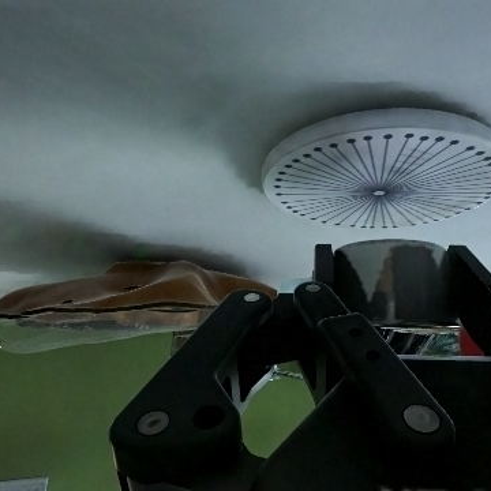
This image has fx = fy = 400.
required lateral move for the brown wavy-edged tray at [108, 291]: left
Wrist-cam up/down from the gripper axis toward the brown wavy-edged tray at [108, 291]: down
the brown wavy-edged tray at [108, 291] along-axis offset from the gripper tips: 10.2 cm
